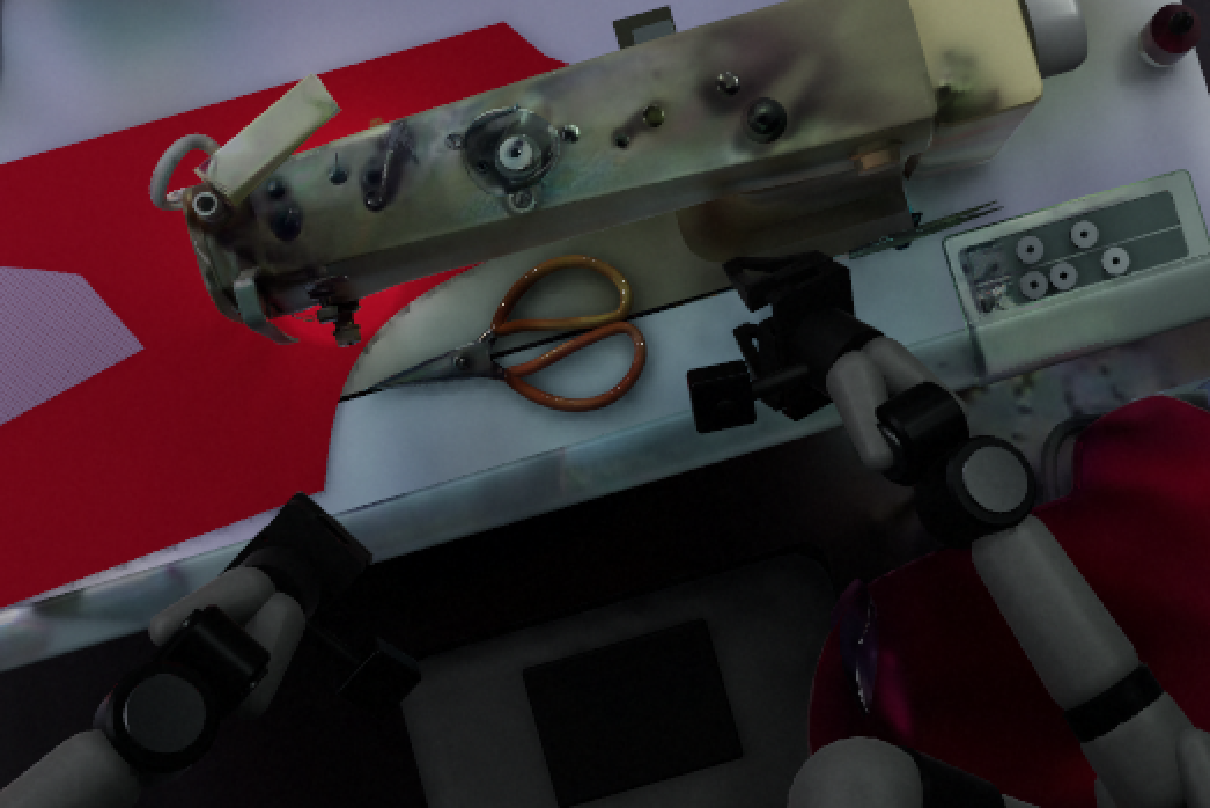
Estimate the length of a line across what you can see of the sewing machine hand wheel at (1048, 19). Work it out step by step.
Actual size ≈ 3.9 cm
Edge pixels: (1024, 27), (1082, 9)
Size in pixels = √((1082 − 1024)² + (27 − 9)²) = 61 px
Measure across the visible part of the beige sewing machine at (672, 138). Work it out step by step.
Actual size ≈ 55.7 cm
Edge pixels: (201, 272), (1029, 38)
Size in pixels = √((1029 − 201)² + (272 − 38)²) = 860 px
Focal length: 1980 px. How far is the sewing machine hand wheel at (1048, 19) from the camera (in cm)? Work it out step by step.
Depth = focal length × actual size / size in pixels = 1980 × 3.9 / 61 = 126.6 cm
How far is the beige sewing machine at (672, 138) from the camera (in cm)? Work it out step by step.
Depth = focal length × actual size / size in pixels = 1980 × 55.7 / 860 = 128.2 cm
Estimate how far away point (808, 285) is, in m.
1.355
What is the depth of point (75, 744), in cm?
110.6
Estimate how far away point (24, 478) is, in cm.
150.7
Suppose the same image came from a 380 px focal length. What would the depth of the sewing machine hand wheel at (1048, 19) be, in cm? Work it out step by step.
Depth = focal length × actual size / size in pixels = 380 × 3.9 / 61 = 24.3 cm
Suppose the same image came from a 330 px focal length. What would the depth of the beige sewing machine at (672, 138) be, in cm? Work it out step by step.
Depth = focal length × actual size / size in pixels = 330 × 55.7 / 860 = 21.4 cm
